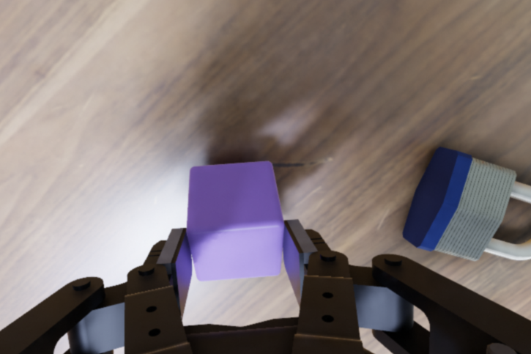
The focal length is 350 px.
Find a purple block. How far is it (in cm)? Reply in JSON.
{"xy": [248, 230], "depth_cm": 14.6}
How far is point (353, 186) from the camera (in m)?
0.203
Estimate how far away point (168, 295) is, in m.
0.087
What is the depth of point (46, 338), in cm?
8.5
